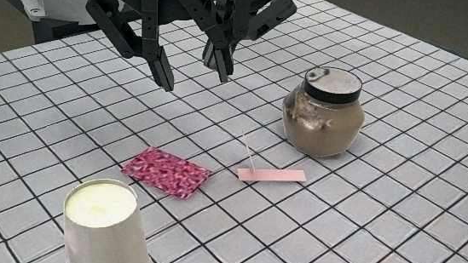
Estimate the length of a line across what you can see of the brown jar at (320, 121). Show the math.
Physical size ≈ 9.0 cm
Edges: (282, 109), (357, 134)
Size in the image = √((357 − 282)² + (134 − 109)²) = 79 px
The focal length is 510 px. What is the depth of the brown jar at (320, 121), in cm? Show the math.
Depth = focal length × physical size / size in the image = 510 × 9.0 / 79 = 58.1 cm
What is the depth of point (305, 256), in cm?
46.7
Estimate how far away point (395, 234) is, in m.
0.50
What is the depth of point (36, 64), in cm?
73.6
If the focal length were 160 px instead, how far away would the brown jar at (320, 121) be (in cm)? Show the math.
Depth = focal length × physical size / size in the image = 160 × 9.0 / 79 = 18.2 cm
